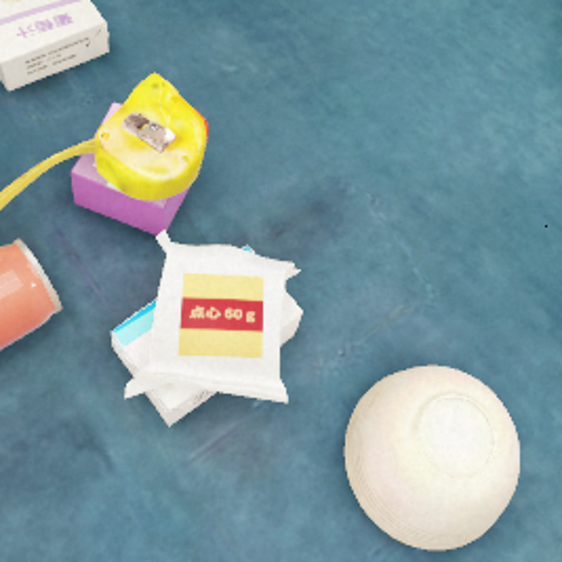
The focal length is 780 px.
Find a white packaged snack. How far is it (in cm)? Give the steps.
Position in the image: (234, 327)
Edges: (208, 389), (236, 248)
Size in the image = √((236 − 208)² + (389 − 248)²) = 144 px
Actual size ≈ 9.0 cm
Depth = focal length × actual size ÷ size in the image = 780 × 9.0 ÷ 144 = 48.8 cm
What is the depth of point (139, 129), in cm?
50.8
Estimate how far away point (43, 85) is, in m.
0.609
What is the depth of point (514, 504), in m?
0.518
